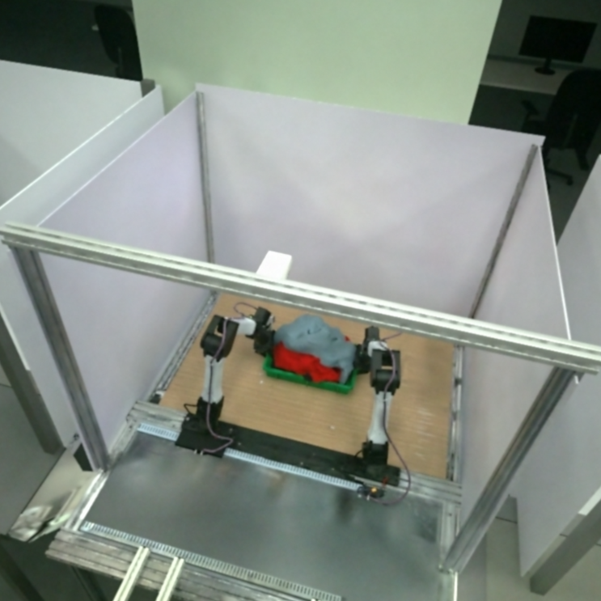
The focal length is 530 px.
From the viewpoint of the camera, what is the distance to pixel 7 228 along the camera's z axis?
115.9 cm

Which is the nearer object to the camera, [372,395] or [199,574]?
[199,574]

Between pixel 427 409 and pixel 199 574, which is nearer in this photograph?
pixel 199 574

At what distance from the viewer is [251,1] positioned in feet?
5.705

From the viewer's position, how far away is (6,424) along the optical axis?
6.319ft

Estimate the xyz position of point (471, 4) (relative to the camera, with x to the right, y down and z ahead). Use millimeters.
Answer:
(514, -891, 1588)

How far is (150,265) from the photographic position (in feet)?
3.614

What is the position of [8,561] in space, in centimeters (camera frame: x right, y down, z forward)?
(-95.3, 85.3, 171.4)

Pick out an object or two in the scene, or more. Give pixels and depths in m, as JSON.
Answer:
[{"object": "green bin", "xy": [283, 375], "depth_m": 2.128}]

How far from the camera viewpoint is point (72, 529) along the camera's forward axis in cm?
166.1

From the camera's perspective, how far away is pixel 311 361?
2042 mm

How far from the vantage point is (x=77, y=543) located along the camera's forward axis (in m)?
1.630

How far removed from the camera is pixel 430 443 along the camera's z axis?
1.968 metres

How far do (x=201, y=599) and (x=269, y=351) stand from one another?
0.904 metres

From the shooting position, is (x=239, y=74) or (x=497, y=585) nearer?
(x=497, y=585)

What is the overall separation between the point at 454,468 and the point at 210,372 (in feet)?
3.151

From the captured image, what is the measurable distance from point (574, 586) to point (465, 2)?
1.804m

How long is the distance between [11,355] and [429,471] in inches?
55.91
